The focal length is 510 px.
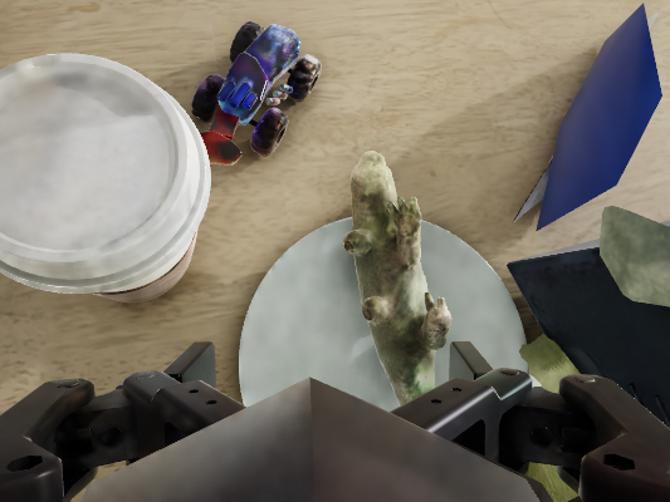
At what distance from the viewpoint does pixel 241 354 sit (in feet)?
0.905

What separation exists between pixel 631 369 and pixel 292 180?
21.6 cm

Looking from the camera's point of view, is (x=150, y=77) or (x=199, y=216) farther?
(x=150, y=77)

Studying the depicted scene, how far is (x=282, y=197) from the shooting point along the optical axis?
320mm

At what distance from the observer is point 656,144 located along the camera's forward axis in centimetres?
38.8

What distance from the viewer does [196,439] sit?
0.205 ft

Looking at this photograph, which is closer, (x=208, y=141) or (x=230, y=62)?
(x=208, y=141)

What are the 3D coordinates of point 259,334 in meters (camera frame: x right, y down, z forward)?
(-0.042, 0.046, 0.284)

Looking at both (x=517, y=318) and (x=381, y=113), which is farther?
(x=381, y=113)

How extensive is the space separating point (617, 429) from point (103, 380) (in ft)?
0.832

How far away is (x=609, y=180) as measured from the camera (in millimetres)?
277

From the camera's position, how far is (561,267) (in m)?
0.263

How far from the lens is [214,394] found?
0.116m

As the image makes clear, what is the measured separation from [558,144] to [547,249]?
0.077 metres

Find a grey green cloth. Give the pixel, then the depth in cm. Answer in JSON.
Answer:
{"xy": [661, 267], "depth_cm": 17.0}

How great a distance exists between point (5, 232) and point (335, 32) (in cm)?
26.4

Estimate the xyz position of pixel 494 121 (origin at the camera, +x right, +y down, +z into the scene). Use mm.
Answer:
(115, -93, 364)

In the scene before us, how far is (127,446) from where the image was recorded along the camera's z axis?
13.5cm
